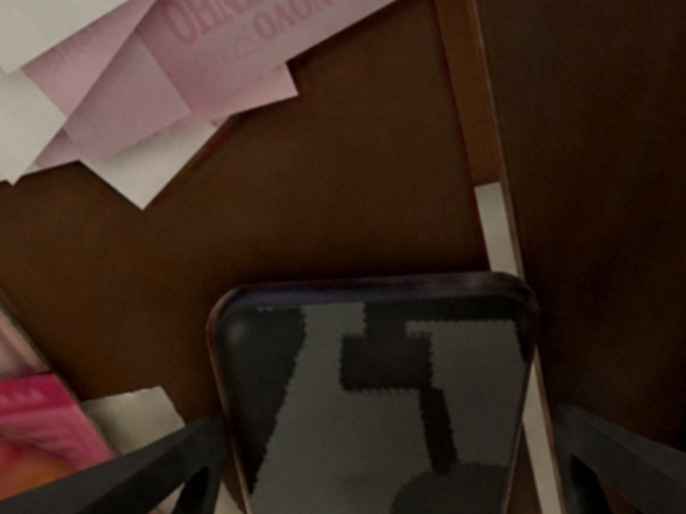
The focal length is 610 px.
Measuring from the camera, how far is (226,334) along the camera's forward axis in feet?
0.467

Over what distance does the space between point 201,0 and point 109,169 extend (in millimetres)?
41

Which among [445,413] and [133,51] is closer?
[133,51]

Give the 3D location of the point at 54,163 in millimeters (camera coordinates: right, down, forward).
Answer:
(-56, -18, 127)

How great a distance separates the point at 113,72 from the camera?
0.115 m

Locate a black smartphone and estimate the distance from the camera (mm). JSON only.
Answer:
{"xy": [402, 410], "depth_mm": 152}

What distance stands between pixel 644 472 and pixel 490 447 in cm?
5.7

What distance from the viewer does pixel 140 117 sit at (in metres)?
0.119

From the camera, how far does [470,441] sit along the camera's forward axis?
156 mm

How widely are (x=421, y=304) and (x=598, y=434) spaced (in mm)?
47

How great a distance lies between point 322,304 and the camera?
13.6cm

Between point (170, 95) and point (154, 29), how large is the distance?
1.1 cm

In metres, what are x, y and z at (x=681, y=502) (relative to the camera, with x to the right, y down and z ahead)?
(0.054, 0.039, 0.091)

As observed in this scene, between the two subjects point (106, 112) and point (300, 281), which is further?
point (300, 281)

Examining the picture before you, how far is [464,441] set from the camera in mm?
156

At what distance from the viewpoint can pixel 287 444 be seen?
160mm

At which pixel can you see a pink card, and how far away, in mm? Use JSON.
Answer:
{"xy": [68, 432], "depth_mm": 168}

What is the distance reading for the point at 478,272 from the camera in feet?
0.449

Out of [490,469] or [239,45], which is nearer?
[239,45]
